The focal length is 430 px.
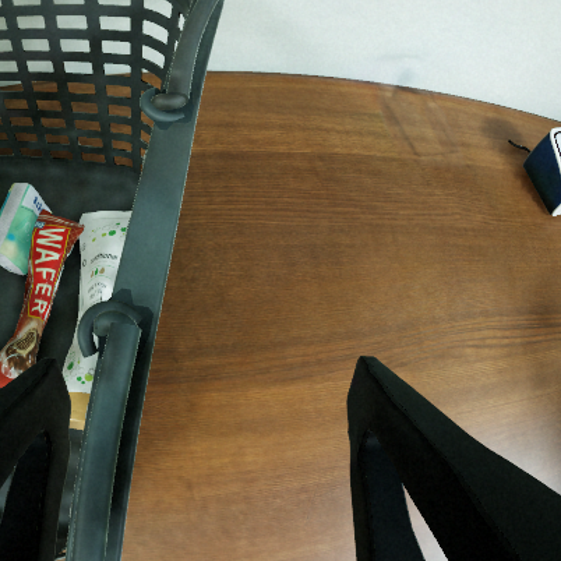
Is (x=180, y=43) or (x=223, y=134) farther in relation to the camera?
(x=223, y=134)

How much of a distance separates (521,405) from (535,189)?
353 millimetres

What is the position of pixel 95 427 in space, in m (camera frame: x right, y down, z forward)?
(-0.051, 0.041, 0.108)

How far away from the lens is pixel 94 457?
105 mm

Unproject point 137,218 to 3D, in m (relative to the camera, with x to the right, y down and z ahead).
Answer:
(-0.049, -0.022, 0.144)

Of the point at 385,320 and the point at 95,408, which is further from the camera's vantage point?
the point at 385,320

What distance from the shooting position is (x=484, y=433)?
1.442 feet

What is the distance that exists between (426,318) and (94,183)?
39.0 centimetres

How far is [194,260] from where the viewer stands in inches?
17.17

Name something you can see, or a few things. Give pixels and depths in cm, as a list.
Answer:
- barcode scanner (549,166): 56.7 cm

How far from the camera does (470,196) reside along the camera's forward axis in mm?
567

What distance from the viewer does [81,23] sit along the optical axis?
16.62 inches

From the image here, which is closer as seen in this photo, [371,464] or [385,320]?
[371,464]

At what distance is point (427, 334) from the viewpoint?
1.533 ft

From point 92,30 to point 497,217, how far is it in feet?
1.791

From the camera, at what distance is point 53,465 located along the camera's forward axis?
7.1 centimetres

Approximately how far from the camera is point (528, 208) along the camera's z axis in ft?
1.944

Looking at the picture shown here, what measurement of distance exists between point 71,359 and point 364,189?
15.16 inches
